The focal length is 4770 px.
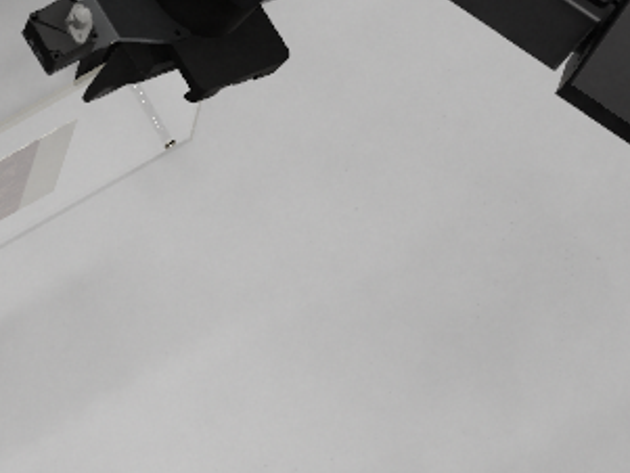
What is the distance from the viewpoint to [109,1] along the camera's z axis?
7.387 feet

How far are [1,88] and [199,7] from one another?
0.373 m

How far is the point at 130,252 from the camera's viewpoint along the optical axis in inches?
101.71

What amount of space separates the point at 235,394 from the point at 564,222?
206 millimetres

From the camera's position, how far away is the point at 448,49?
263.4 centimetres

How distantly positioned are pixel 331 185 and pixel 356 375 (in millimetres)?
110

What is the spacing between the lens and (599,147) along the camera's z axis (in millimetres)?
2619

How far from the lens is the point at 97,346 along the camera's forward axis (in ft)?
8.411

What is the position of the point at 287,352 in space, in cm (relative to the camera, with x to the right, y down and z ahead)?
(-1.5, 6.3, 256.8)

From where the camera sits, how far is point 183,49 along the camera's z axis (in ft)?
7.438

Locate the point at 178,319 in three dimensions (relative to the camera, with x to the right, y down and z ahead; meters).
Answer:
(-0.073, 0.045, 2.572)

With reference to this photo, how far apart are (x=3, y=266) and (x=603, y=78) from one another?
1.537 ft

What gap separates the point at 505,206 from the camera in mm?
2604

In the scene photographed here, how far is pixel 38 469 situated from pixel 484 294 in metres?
0.261

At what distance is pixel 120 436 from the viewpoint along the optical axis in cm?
254.7

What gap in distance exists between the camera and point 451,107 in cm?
262.2

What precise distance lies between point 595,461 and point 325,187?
0.694 ft

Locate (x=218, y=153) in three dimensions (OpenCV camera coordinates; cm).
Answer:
(-5.3, -4.5, 260.6)
